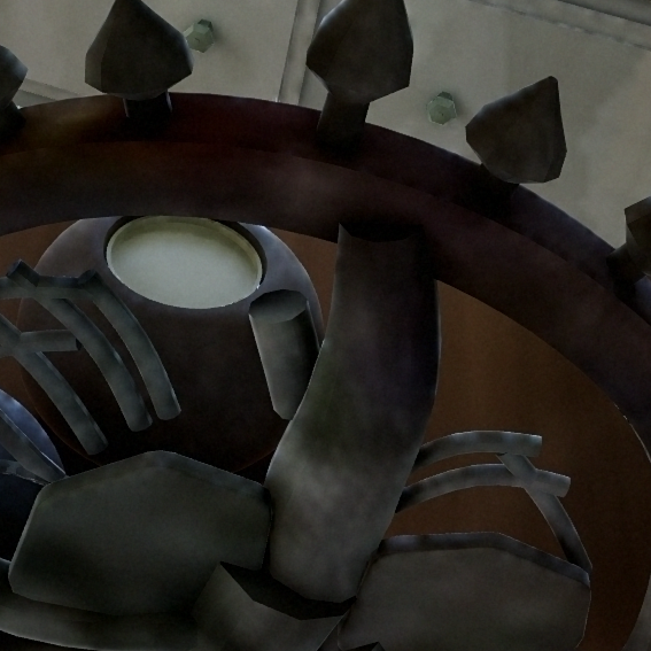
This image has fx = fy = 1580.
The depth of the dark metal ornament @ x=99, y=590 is 184 mm.
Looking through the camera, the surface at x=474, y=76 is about 1597 mm away.
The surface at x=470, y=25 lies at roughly 1564 mm from the camera.
